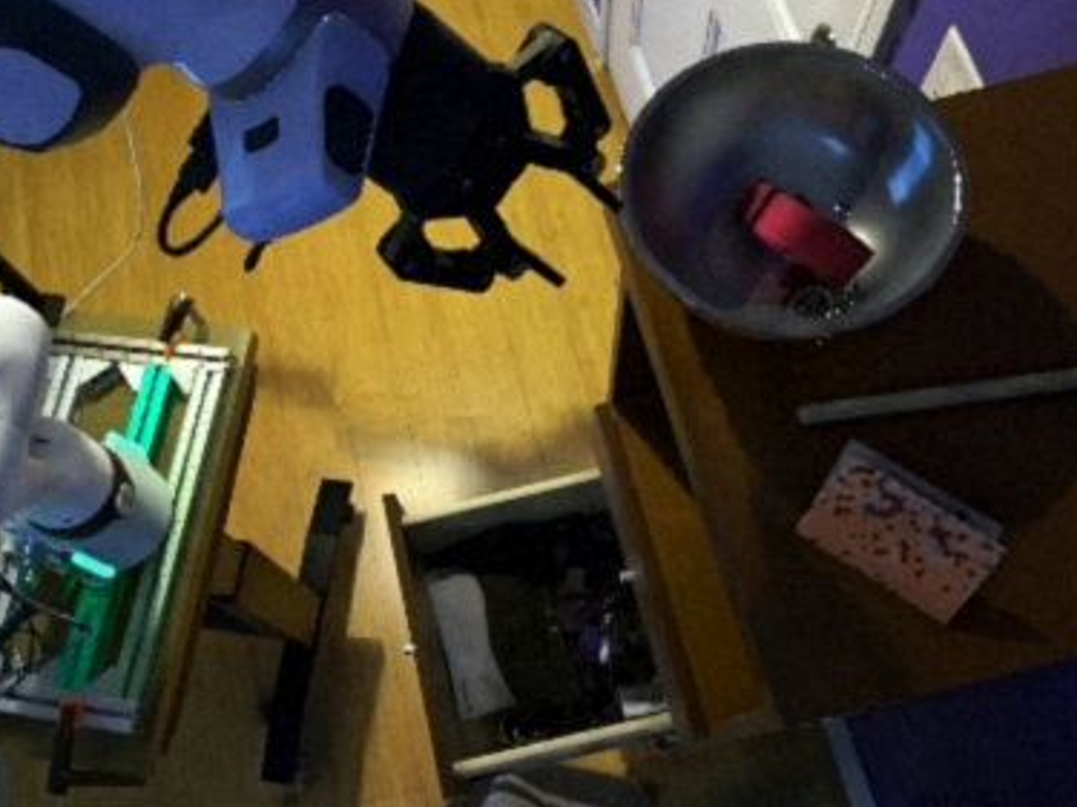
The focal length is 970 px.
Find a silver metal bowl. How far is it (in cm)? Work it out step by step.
Position in the image: (920, 211)
Opposite edges: (618, 189), (970, 189)
Size in the image = 970 − 618 = 352 px
Physical size ≈ 19.6 cm
Distance from the camera = focal length × physical size / size in the image = 970 × 19.6 / 352 = 54.0 cm
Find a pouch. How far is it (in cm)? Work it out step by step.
Position in the image: (504, 664)
Opposite edges: (484, 557), (518, 700)
Size in the image = √((518 − 484)² + (700 − 557)²) = 147 px
Physical size ≈ 18.0 cm
Distance from the camera = focal length × physical size / size in the image = 970 × 18.0 / 147 = 118.8 cm
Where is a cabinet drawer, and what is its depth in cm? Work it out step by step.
Position in the image: (639, 541)
Opposite edges: (594, 422), (691, 740)
Size in the image = √((691 − 594)² + (740 − 422)²) = 332 px
Physical size ≈ 33.9 cm
Distance from the camera = focal length × physical size / size in the image = 970 × 33.9 / 332 = 99.0 cm
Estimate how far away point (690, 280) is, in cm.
62.0
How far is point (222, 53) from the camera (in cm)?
35.7
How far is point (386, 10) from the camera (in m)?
0.371
